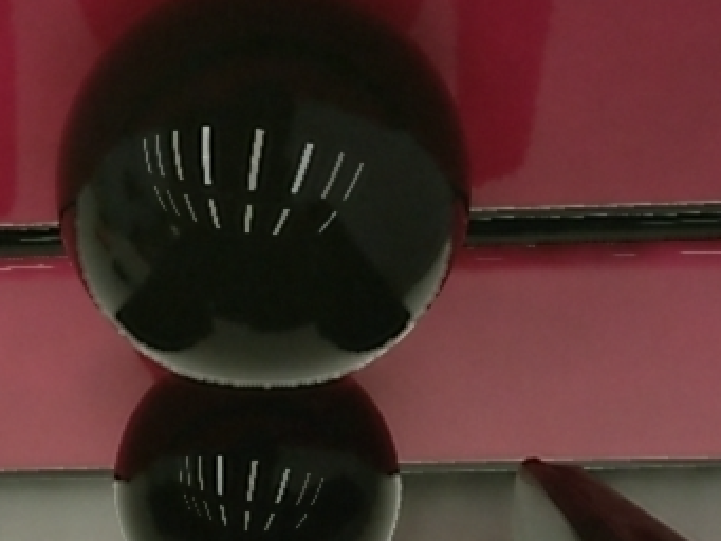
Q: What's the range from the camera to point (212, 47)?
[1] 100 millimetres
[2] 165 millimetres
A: 1
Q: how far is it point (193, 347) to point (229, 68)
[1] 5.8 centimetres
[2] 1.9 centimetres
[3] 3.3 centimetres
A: 2
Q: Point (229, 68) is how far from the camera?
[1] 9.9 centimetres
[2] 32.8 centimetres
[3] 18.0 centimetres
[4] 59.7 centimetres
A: 1
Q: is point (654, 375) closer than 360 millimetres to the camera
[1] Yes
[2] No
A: 1
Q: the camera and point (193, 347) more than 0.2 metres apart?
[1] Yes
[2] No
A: 2
